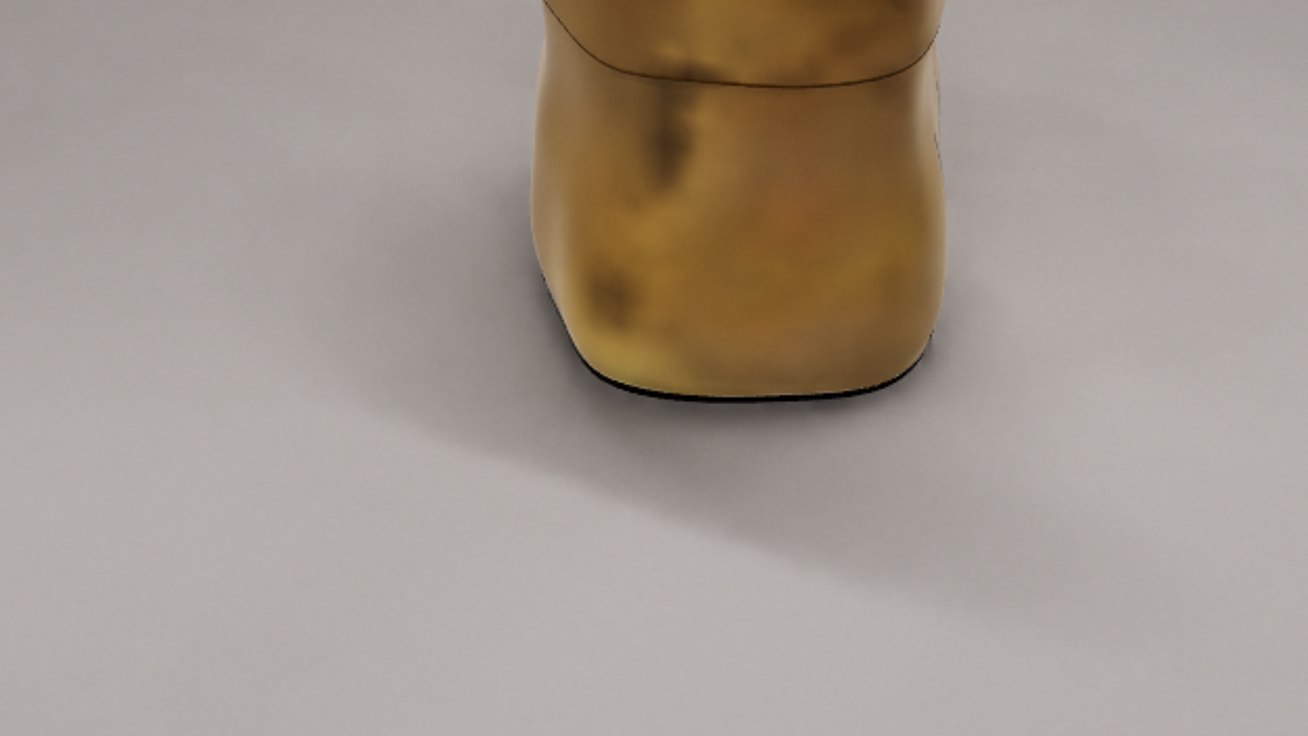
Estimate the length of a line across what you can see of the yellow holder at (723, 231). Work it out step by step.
Real span ≈ 6.3 cm
Edges: (539, 67), (939, 67)
Span in pixels = 939 - 539 = 400 px
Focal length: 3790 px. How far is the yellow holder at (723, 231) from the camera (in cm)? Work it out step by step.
Distance from the camera = focal length · real span / span in pixels = 3790 · 6.3 / 400 = 59.7 cm
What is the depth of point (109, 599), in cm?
55.4
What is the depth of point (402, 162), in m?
0.653
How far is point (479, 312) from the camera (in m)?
0.616
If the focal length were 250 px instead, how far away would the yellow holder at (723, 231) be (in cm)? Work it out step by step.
Distance from the camera = focal length · real span / span in pixels = 250 · 6.3 / 400 = 3.9 cm
